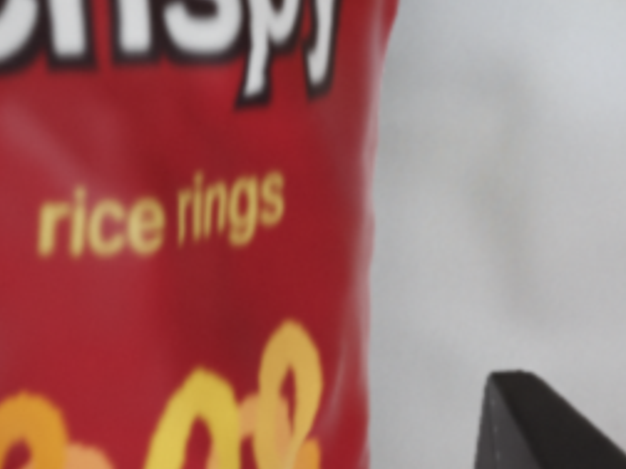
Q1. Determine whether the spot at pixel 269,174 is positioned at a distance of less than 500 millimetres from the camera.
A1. Yes

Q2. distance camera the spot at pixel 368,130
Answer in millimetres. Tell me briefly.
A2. Looks like 268 millimetres.

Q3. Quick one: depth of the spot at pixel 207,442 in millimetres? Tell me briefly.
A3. 247 millimetres or so.

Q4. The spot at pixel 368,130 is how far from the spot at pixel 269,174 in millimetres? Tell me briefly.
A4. Just about 26 millimetres.

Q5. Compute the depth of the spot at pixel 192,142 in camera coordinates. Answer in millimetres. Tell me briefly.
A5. Depth: 235 millimetres.

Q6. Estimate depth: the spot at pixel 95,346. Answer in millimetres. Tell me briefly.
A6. I'd estimate 234 millimetres.

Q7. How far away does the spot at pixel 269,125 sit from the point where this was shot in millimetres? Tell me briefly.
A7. It's about 244 millimetres away.

